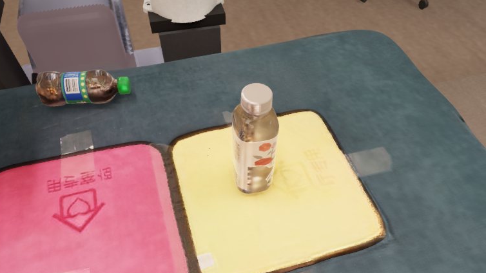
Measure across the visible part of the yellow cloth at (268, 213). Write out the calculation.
True size ≈ 29.6 cm
Endpoints: (185, 222), (375, 203)
Apparent size = √((375 − 185)² + (222 − 203)²) = 191 px
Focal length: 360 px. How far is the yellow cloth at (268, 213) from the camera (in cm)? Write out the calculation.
Depth = focal length × true size ÷ apparent size = 360 × 29.6 ÷ 191 = 55.8 cm
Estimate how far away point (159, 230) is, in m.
0.53
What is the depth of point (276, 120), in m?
0.47
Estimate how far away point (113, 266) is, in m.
0.50
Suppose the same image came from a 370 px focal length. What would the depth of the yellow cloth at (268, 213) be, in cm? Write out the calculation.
Depth = focal length × true size ÷ apparent size = 370 × 29.6 ÷ 191 = 57.3 cm
